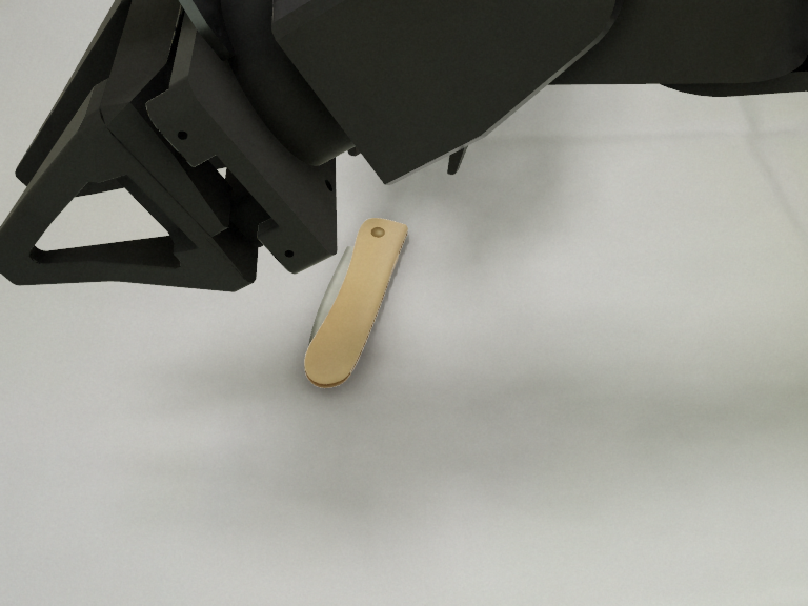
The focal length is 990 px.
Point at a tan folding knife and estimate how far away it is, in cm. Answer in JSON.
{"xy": [348, 324], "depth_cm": 44.1}
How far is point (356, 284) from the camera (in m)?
0.456
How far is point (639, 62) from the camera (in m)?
0.259
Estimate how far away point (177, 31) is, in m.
0.267
